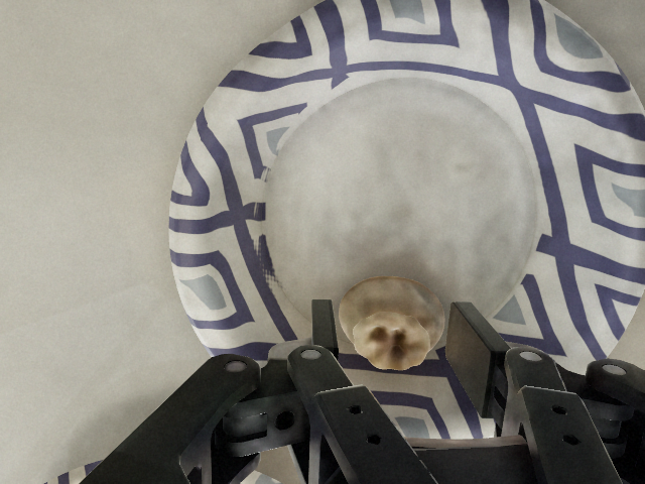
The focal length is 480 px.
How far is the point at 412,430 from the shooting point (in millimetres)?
164

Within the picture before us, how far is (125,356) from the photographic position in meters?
0.19

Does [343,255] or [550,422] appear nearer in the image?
[550,422]

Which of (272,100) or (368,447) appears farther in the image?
(272,100)

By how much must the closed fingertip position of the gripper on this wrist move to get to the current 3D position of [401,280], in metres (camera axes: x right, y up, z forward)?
(0.006, 0.015, 0.008)

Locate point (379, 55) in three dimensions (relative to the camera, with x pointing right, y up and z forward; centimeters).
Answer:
(1.7, 5.6, 14.4)

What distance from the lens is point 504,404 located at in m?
0.13

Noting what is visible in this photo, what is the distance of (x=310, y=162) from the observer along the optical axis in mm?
171

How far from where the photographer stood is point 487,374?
0.13 metres

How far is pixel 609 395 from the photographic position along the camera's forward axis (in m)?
0.11

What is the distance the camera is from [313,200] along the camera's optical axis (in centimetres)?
17.5

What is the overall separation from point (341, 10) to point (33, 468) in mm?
222

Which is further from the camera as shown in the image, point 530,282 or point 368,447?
point 530,282

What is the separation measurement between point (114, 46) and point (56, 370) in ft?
0.42

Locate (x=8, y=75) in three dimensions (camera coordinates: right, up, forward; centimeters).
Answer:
(-10.8, 5.7, 16.3)

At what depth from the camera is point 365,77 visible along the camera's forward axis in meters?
0.15

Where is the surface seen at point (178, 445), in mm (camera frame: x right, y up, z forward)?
(-26, -37, 87)

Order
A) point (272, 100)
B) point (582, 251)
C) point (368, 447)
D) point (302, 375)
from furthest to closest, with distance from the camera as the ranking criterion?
point (582, 251) > point (272, 100) > point (302, 375) > point (368, 447)

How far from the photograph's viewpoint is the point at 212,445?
11.9cm

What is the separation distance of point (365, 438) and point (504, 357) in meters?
0.06

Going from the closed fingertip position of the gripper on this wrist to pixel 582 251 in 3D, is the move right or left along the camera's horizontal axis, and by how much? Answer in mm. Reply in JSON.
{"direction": "right", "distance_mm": 63}

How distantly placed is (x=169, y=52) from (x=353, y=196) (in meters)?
0.08

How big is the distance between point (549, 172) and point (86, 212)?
6.56 inches

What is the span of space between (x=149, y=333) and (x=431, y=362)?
0.367ft

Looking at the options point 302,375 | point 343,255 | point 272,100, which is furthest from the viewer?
point 343,255

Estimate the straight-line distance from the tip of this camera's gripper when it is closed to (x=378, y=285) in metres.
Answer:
0.01

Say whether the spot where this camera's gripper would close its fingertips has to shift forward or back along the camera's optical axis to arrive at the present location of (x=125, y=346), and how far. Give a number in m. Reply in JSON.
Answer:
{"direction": "forward", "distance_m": 0.023}
